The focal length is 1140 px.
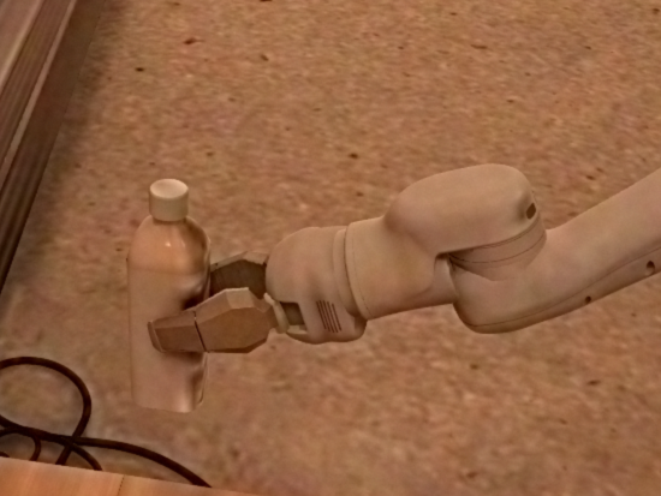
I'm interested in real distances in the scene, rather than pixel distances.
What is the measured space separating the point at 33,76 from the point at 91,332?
0.473 meters

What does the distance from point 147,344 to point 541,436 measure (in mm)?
1146

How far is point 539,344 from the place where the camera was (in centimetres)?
212.7

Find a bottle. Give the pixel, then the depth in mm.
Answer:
(182, 383), 939 mm

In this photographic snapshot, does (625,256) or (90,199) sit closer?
(625,256)

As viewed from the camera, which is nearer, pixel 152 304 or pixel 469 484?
pixel 152 304

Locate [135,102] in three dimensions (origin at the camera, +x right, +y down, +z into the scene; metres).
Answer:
(-0.472, -0.352, 2.739)

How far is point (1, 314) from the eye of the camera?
2.032 m

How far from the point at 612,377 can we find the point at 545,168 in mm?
728

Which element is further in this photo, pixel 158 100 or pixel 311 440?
pixel 158 100

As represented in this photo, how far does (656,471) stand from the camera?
6.179ft

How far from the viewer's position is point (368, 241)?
2.779 feet

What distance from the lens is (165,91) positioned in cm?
279.9

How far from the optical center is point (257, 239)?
231.3 centimetres

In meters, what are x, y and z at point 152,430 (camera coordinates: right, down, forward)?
(-0.291, 0.298, 1.830)

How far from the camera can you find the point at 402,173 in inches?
101.85

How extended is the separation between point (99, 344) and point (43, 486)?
88.9 centimetres

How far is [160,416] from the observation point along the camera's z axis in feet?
6.101
